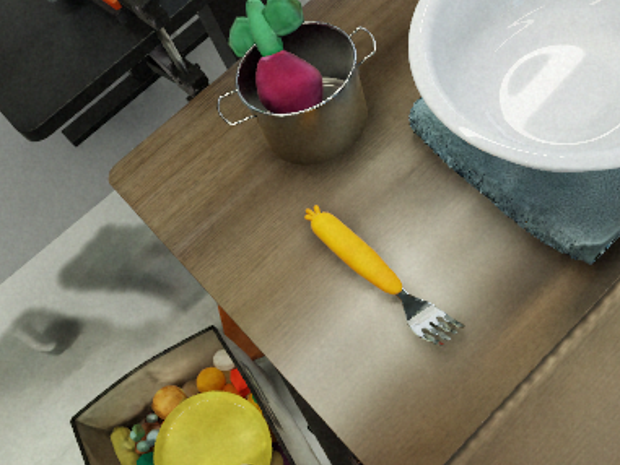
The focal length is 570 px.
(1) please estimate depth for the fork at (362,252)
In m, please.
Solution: 0.401
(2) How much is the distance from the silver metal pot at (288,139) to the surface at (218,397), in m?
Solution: 0.597
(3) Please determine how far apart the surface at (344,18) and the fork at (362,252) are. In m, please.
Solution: 0.260
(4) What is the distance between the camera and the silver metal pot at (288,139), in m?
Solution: 0.444
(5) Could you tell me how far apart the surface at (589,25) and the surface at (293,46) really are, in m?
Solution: 0.228
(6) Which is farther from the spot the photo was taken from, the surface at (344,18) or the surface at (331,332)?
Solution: surface at (344,18)
